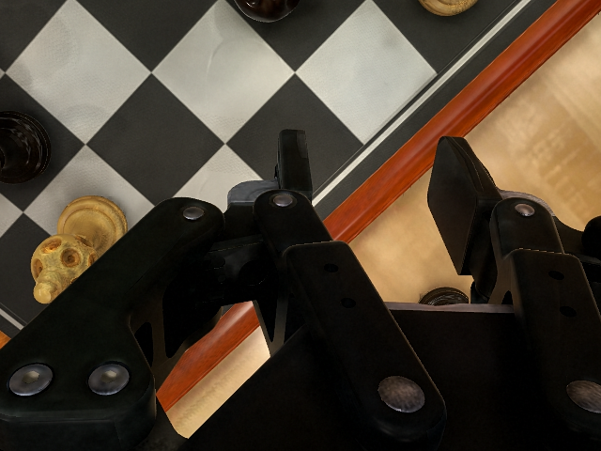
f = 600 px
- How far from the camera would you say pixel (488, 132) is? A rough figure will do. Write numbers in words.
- twenty-seven centimetres
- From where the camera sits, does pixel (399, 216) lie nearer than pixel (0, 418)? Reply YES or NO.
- NO
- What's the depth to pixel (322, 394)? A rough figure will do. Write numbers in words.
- eight centimetres
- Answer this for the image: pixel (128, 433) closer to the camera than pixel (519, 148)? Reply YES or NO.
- YES
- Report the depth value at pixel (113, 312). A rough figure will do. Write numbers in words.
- nine centimetres
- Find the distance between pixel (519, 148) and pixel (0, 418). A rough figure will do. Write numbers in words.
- twenty-five centimetres
